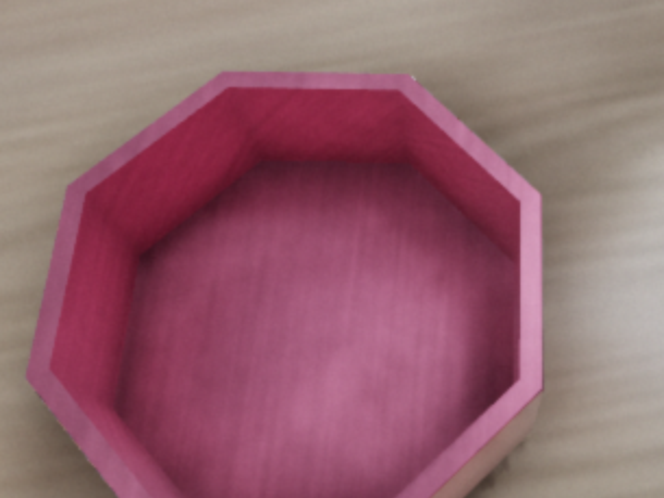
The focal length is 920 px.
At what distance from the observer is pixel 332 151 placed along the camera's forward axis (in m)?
0.152

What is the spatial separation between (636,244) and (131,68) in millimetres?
95

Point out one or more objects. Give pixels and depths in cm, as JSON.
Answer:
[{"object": "pink octagonal container", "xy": [388, 325], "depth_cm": 14.3}]

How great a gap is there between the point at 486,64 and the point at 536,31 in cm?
1.2

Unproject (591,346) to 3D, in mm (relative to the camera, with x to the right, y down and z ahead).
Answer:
(41, 15, 141)

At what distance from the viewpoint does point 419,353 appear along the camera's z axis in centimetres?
14.0

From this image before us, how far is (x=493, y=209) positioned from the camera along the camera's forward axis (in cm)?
13.5

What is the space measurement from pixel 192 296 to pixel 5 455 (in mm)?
36

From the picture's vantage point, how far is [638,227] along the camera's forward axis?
5.80 inches

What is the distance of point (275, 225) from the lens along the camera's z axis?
0.152m

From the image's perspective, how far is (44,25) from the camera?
180mm

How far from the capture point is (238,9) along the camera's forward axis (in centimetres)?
17.5

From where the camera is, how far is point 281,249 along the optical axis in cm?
15.1

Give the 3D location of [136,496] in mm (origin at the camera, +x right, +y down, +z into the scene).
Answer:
(-23, 30, 116)
